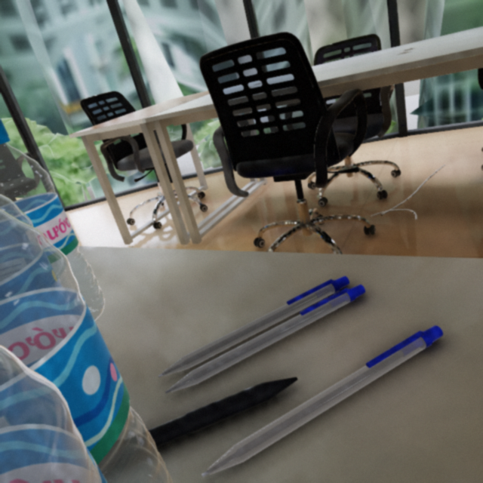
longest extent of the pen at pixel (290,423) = 13.9cm
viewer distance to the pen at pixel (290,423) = 18.5cm
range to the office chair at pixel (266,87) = 147.7cm
